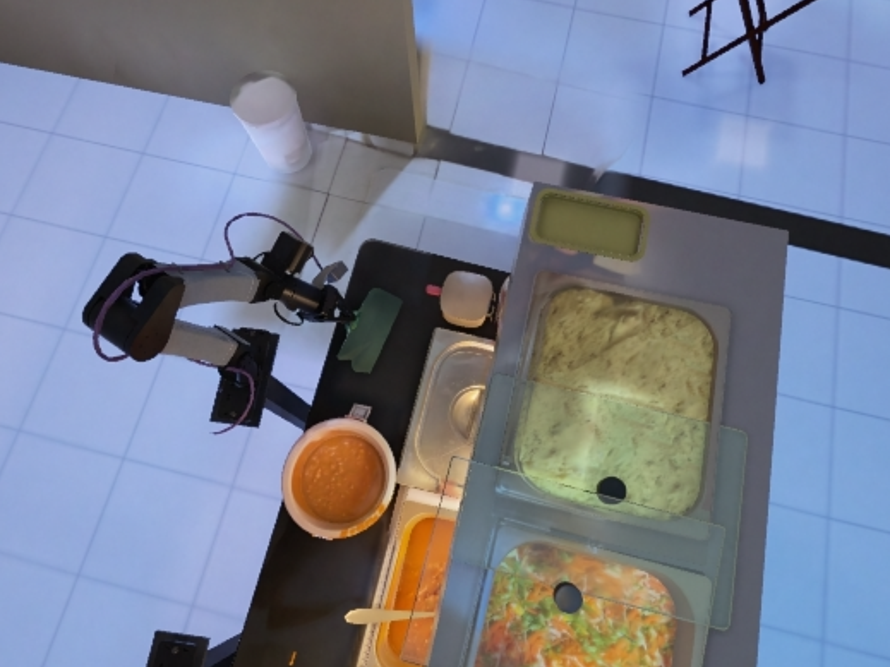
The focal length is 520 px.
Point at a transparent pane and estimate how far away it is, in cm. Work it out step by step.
Position in the image: (494, 585)
Edge pixels: (425, 560), (706, 634)
Size in the image = sqrt((706 - 425)^2 + (634 - 560)^2) = 291 px
Real size: about 33.9 cm
Distance from the camera = focal length * real size / size in the image = 520 * 33.9 / 291 = 60.6 cm
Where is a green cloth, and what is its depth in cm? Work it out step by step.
Position in the image: (383, 309)
Edge pixels: (351, 362), (384, 290)
Size in the image = sqrt((384 - 351)^2 + (362 - 290)^2) = 79 px
Real size: about 17.9 cm
Distance from the camera = focal length * real size / size in the image = 520 * 17.9 / 79 = 117.8 cm
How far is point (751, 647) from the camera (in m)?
0.621
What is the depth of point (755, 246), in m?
0.756
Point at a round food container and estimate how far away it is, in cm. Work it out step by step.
Position in the image: (335, 467)
Edge pixels: (284, 504), (390, 451)
Size in the image = sqrt((390 - 284)^2 + (504 - 451)^2) = 119 px
Real size: about 22.2 cm
Distance from the camera = focal length * real size / size in the image = 520 * 22.2 / 119 = 97.0 cm
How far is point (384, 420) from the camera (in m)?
1.106
